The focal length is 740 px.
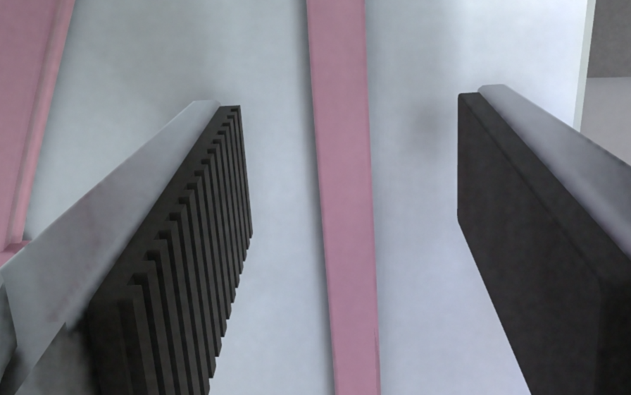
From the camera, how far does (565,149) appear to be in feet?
0.245

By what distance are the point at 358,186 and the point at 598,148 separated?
59 mm

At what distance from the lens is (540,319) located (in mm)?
66

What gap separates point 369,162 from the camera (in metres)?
0.127

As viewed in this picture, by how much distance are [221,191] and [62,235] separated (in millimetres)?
30

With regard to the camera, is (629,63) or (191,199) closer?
(191,199)

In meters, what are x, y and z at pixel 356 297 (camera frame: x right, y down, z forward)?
(0.008, 0.019, 0.138)

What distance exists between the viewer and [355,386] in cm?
14.6

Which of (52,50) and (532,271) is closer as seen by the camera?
(532,271)

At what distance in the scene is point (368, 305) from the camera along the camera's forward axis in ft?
0.453

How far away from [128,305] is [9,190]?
0.093 meters

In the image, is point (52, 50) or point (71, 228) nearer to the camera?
point (71, 228)

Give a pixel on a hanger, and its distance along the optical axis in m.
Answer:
(343, 256), 0.134 m

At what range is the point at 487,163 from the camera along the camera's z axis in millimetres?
87

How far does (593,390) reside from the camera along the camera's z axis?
0.052 m

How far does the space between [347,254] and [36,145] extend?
0.197 feet

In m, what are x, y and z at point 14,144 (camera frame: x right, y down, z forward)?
(-0.052, -0.009, 0.129)

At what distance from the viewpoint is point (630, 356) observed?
0.050 metres
